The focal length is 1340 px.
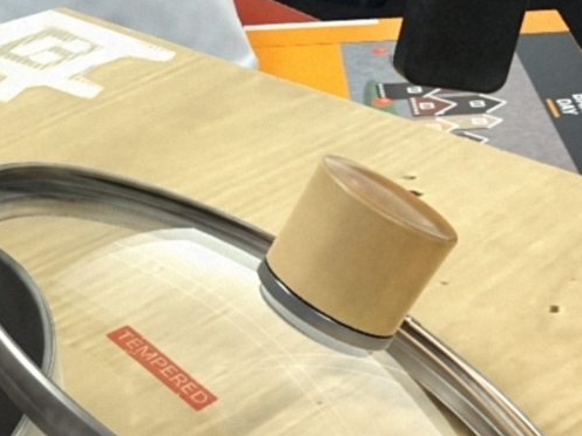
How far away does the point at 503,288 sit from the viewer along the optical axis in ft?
1.42

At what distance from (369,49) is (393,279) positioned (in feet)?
2.40

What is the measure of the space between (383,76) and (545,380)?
587 mm

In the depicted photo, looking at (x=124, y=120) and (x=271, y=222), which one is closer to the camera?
(x=271, y=222)

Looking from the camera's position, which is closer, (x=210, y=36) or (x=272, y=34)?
(x=210, y=36)

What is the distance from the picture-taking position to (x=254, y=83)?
59.4cm

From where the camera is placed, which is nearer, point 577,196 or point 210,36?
point 577,196

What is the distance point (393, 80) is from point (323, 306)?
2.211 feet

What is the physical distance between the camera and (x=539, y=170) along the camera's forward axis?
0.51 meters

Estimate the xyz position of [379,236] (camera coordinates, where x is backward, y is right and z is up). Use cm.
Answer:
(-28.1, 1.9, -0.4)

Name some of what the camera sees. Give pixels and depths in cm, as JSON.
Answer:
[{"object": "clear glass lid", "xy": [180, 366], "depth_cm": 25.5}]

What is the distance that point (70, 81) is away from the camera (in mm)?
605

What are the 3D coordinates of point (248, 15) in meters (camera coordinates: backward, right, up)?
(-1.215, -0.039, 0.184)

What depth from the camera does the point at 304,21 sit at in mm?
1194

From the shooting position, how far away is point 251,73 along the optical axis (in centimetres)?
60.5

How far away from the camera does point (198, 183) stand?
1.674ft

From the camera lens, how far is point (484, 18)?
0.24 m

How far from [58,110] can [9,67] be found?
59 millimetres
